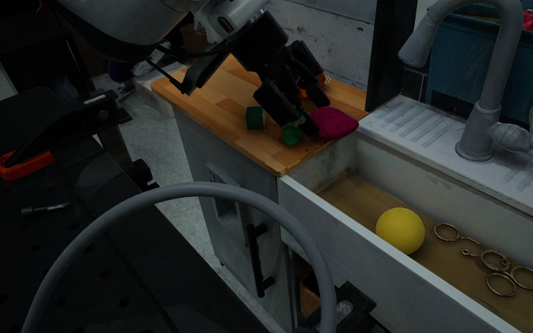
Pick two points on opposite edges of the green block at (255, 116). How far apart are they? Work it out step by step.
True size ≈ 3.7 cm
Edges: (255, 106), (255, 129)
Apparent size = 129 − 106 = 23 px
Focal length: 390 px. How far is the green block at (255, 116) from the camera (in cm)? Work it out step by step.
Depth = focal length × true size / apparent size = 390 × 3.7 / 23 = 62.7 cm
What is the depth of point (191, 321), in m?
0.21
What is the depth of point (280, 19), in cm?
76.7
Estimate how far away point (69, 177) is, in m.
0.32
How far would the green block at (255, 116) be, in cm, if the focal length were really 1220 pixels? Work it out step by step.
Depth = focal length × true size / apparent size = 1220 × 3.7 / 23 = 196.3 cm
